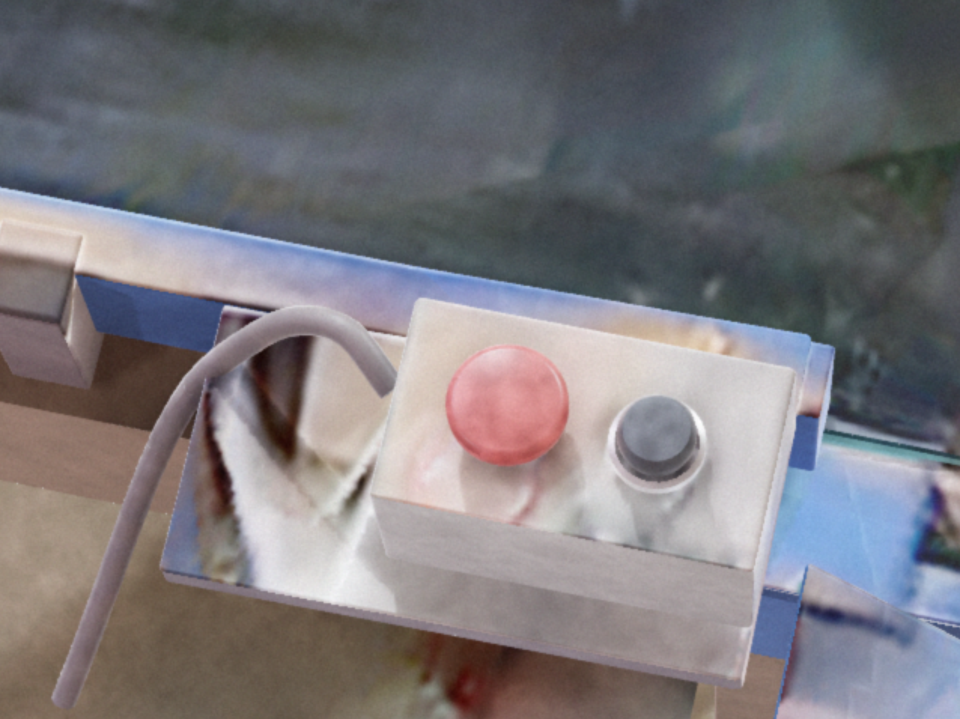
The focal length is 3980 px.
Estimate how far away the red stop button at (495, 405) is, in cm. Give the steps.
Physical span: about 3.9 cm
Edge pixels: (445, 405), (569, 405)
Span in pixels = 569 - 445 = 124 px
Distance = focal length * physical span / span in pixels = 3980 * 3.9 / 124 = 125.2 cm
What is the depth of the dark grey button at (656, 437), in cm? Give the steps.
Physical span: about 2.6 cm
Edge pixels: (656, 394), (656, 476)
Span in pixels = 476 - 394 = 82 px
Distance = focal length * physical span / span in pixels = 3980 * 2.6 / 82 = 126.2 cm
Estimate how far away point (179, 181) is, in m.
1.44
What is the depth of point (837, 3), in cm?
143.6
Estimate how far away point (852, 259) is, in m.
1.41
